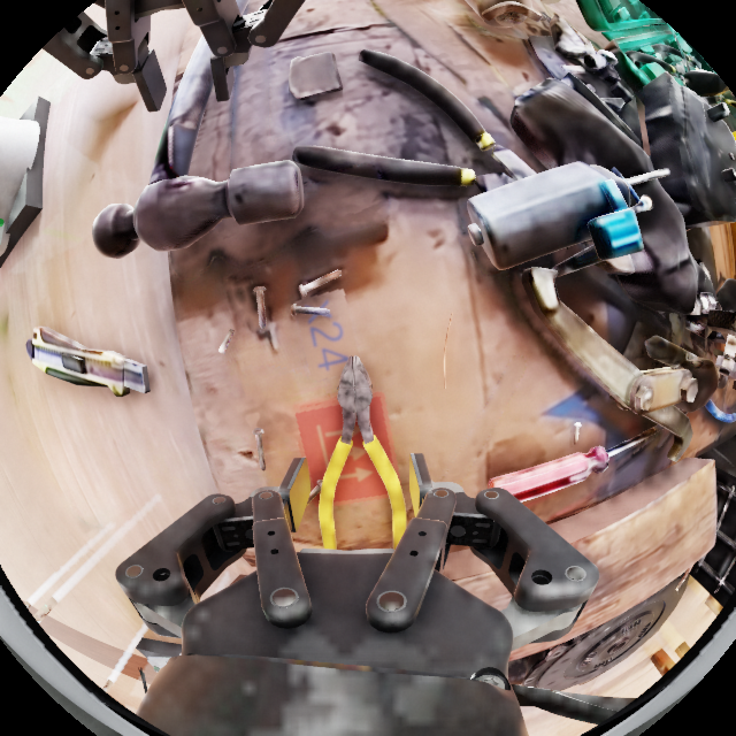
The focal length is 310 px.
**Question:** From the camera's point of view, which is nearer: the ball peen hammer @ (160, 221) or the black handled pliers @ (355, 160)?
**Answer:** The nearer one is the ball peen hammer.

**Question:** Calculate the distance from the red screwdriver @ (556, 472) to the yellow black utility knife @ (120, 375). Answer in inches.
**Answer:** Looks like 11.0 inches.

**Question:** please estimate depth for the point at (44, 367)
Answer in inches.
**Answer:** The point at (44, 367) sits about 6.2 inches away.

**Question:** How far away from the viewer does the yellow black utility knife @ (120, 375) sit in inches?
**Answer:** That's 6.4 inches.

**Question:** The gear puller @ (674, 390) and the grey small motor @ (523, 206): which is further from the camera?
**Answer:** It would be the gear puller.

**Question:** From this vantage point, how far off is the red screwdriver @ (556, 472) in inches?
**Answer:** It's 6.1 inches away.

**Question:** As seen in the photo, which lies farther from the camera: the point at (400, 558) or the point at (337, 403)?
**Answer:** The point at (337, 403) is further.

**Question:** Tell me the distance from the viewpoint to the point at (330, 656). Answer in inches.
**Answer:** About 1.9 inches from the camera.

